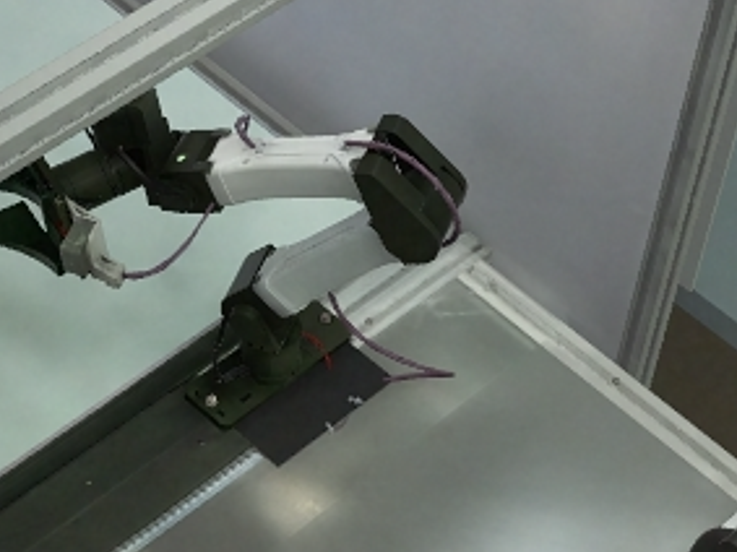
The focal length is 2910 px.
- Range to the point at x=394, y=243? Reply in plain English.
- The point at x=394, y=243 lies at roughly 2.91 metres from the camera.
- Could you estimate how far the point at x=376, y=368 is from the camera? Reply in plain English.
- The estimated depth of the point at x=376, y=368 from the camera is 3.20 metres.
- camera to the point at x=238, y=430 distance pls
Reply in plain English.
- The camera is separated from the point at x=238, y=430 by 3.13 metres.
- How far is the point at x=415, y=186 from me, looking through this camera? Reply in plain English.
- In camera coordinates, the point at x=415, y=186 has a depth of 2.91 metres.
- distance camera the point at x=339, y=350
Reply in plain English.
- From the viewpoint of this photo, the point at x=339, y=350 is 3.22 metres away.
